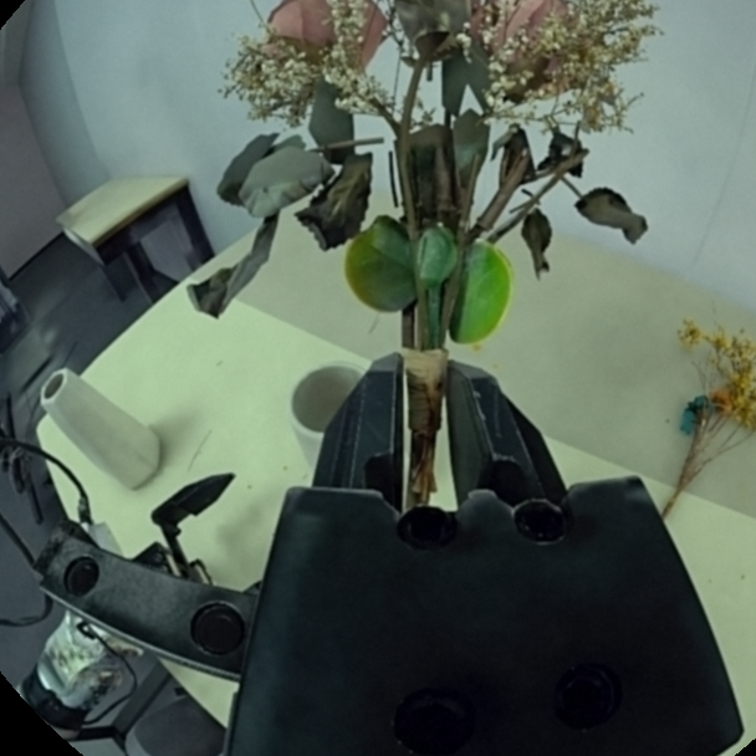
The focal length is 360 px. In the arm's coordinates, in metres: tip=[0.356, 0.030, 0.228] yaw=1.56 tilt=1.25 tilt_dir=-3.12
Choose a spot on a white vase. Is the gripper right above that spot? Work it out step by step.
White vase: at (101, 440)
Where the gripper would land: (428, 530)
Offset right in the image ≈ -0.305 m
Offset up in the image ≈ 0.029 m
Image right, in the arm's axes = (cos(yaw), sin(yaw)) = (cos(1.56), sin(1.56)) = (0.011, 1.000)
Image up, in the arm's axes = (-sin(yaw), cos(yaw)) = (-1.000, 0.011)
Move = offset right · image right + offset up · image up = -0.305 · (0.011, 1.000) + 0.029 · (-1.000, 0.011) = (-0.032, -0.305) m
Goal = tip + move = (0.356, 0.030) + (-0.032, -0.305) = (0.324, -0.275) m
Distance to move = √((-0.032)² + (-0.305)²) = 0.307 m
Lined up (within 0.02 m)? 0.307 ≥ 0.02, so no
